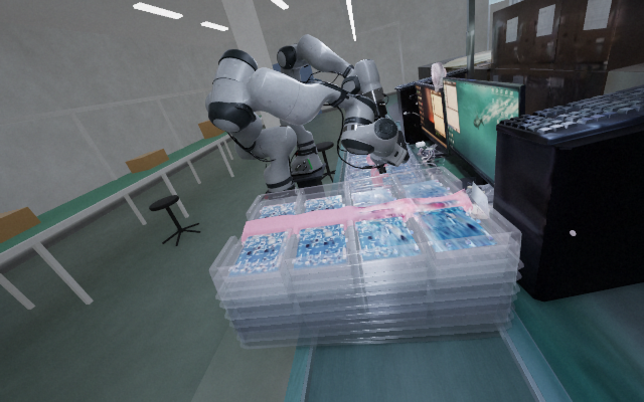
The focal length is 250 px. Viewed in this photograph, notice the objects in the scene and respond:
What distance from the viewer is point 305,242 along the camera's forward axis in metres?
0.569

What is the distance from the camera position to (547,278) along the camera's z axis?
0.515 metres

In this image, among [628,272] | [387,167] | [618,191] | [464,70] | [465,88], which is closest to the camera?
[618,191]

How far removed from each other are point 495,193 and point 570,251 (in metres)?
0.175

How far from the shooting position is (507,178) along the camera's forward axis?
0.544 m

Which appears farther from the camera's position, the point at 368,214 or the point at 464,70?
the point at 464,70

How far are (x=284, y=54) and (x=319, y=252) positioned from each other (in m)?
1.092

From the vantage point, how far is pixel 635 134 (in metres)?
0.388

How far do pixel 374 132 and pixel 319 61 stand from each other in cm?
63.1

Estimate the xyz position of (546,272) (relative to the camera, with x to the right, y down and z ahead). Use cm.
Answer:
(45.5, 14.6, 51.0)

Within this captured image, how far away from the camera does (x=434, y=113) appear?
1.283m

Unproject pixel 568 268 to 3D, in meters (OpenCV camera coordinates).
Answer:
(0.492, 0.136, 0.504)

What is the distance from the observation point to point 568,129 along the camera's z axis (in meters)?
0.424

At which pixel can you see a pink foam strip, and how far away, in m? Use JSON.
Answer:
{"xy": [368, 214], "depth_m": 0.606}

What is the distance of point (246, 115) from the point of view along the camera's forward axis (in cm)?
64.8

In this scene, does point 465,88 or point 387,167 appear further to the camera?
point 387,167

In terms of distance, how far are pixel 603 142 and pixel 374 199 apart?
427mm

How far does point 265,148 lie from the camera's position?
95.9 centimetres

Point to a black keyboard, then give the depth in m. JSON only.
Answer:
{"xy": [587, 118], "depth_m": 0.429}
